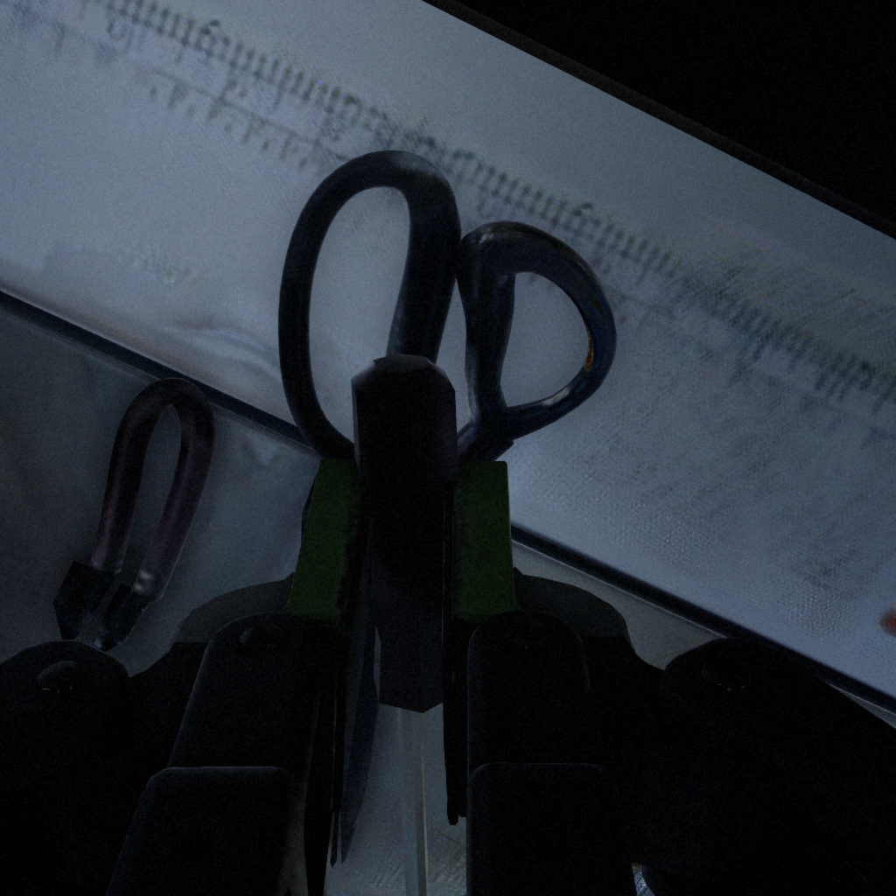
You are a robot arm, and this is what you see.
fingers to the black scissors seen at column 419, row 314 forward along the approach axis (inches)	5
